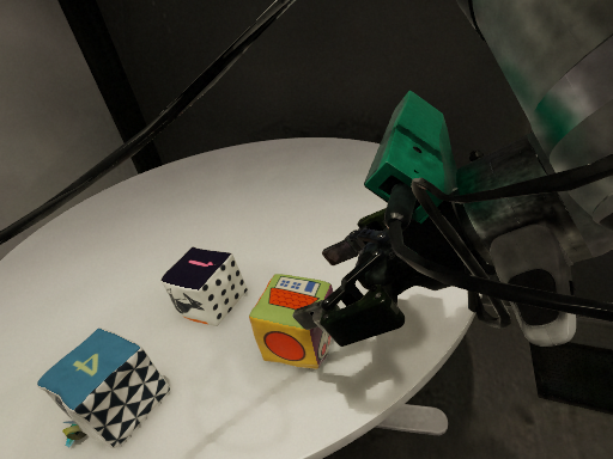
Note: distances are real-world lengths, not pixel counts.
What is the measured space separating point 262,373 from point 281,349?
1.80 inches

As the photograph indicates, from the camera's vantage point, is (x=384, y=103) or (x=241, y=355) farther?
(x=384, y=103)

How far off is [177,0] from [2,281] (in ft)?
3.19

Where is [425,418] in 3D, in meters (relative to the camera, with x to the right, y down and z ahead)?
(0.356, 0.566, 1.012)

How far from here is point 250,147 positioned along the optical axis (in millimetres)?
1103

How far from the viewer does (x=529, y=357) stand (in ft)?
3.72

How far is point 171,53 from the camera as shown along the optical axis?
1.22 meters

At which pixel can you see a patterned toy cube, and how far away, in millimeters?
[91,383], 332 millimeters

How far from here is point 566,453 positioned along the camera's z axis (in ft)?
2.96

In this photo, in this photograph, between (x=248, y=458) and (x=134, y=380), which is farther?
(x=134, y=380)

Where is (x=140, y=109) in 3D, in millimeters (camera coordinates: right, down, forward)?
(-699, -508, 1430)

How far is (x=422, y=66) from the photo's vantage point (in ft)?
3.10

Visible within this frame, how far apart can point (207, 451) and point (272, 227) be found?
0.41 m

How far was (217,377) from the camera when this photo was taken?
1.354 feet

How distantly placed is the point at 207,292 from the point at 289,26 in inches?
35.48

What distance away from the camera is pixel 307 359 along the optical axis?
385 millimetres

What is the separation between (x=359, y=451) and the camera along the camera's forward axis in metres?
0.98

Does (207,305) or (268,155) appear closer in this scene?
(207,305)
